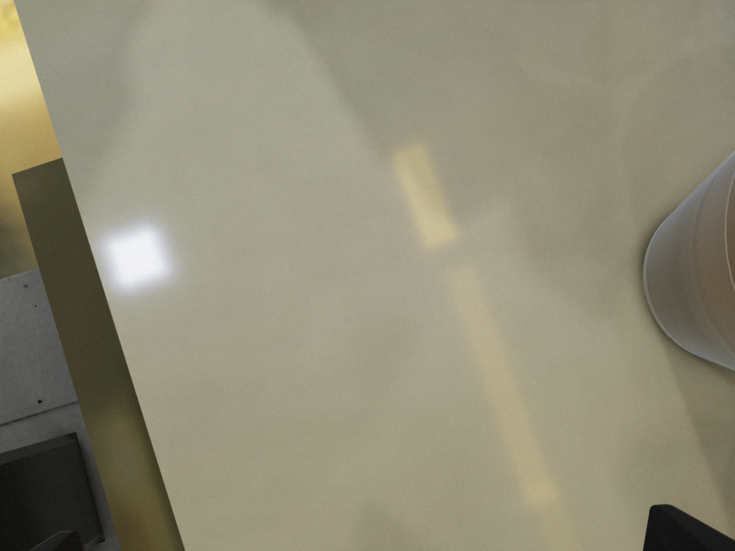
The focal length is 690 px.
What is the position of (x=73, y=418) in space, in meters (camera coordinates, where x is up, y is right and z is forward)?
(-0.158, -0.325, 0.764)

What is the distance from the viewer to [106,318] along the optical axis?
34.4 centimetres

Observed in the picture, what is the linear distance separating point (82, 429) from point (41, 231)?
48.0cm

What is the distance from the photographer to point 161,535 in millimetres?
333

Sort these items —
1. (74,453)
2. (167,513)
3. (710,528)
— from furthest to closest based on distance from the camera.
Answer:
(74,453)
(167,513)
(710,528)

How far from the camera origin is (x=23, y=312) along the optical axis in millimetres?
775

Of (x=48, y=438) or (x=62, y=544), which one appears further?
(x=48, y=438)

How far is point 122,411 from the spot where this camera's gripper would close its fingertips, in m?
0.260

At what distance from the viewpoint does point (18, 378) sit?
766mm

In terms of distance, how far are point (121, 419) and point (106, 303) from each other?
2.26 inches

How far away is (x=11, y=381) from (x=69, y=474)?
13.2 centimetres

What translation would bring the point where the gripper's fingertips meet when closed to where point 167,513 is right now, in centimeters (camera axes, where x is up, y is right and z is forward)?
(-7.2, -9.6, 22.5)

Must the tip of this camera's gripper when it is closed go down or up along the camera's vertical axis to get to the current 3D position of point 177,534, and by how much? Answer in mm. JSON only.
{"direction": "down", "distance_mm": 81}

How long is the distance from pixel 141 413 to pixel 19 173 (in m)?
0.137

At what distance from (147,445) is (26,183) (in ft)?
0.479

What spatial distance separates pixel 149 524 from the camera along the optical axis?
333 millimetres

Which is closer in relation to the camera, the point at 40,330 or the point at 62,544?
the point at 62,544

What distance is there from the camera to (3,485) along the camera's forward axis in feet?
1.963

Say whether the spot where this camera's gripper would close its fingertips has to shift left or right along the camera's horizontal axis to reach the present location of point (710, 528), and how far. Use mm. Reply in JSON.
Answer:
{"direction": "right", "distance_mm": 48}

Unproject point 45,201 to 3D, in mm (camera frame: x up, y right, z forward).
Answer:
(38, -163, 350)

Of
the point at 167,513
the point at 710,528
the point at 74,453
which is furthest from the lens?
the point at 74,453

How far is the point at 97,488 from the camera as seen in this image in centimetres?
75.6

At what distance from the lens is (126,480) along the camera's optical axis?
0.336 m

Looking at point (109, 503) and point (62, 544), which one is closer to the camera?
point (62, 544)

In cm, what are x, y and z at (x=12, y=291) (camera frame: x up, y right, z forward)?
(-1.8, -39.8, 77.8)

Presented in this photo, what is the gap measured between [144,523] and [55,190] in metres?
0.171

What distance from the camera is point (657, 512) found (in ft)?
0.339
